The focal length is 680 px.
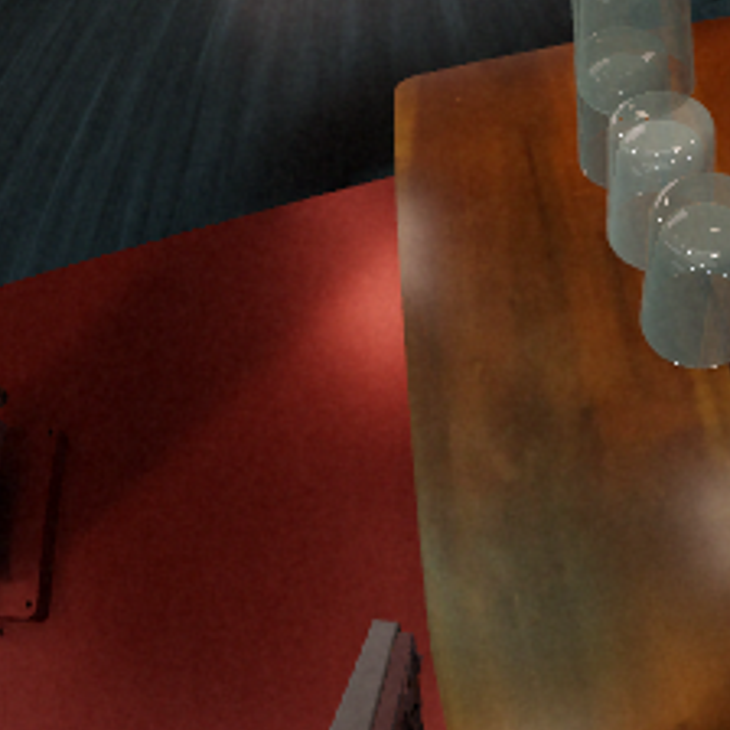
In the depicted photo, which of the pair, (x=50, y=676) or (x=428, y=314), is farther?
(x=50, y=676)

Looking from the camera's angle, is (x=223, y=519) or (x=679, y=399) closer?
(x=679, y=399)

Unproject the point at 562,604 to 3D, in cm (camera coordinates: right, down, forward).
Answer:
(6.3, 8.5, 21.9)

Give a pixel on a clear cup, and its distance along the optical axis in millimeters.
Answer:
(695,252), 192 millimeters

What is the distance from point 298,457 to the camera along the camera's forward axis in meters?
0.480

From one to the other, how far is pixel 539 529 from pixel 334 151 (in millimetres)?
923

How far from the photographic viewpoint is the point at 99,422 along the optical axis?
557mm

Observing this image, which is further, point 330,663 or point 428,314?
point 330,663

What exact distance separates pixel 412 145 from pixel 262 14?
1279 mm

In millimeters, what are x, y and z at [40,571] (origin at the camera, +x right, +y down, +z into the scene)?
(-256, 170, 483)

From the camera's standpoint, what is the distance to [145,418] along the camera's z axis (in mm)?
543

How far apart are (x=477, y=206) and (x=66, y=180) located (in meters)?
1.216

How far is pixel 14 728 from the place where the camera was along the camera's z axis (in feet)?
1.434

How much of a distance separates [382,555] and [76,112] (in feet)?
4.639

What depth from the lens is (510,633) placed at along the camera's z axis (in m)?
0.221

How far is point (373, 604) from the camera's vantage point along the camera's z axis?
0.411 metres

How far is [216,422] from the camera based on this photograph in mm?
518

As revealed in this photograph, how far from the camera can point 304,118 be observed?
1133 mm
